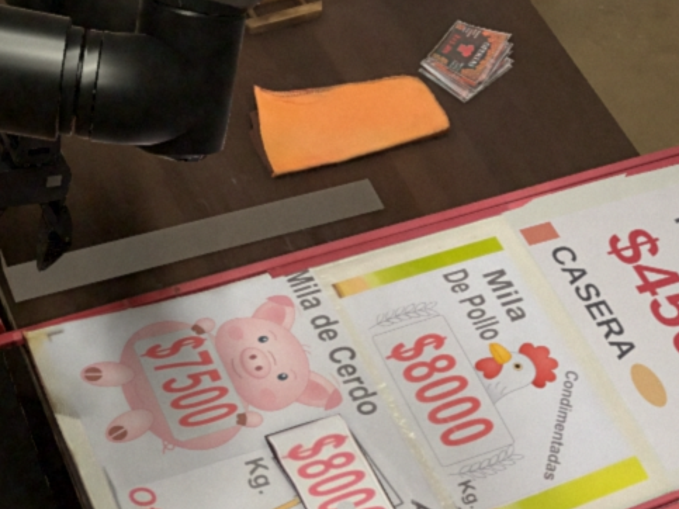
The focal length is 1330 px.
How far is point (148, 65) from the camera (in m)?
0.92
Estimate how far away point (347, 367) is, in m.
1.42
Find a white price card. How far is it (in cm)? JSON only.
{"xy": [308, 461], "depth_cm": 133.5}
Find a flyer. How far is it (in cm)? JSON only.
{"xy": [464, 61], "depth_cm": 171.0}
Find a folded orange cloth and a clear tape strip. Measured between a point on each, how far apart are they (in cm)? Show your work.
Folded orange cloth: at (335, 125), depth: about 160.6 cm
Clear tape strip: at (35, 284), depth: about 143.2 cm
Offset across the image: about 37.5 cm
Depth offset = 160.6 - 143.2 = 17.4 cm
Total distance = sqrt(offset across the image^2 + depth offset^2) = sqrt(37.5^2 + 17.4^2) = 41.3 cm
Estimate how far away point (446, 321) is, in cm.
146.5
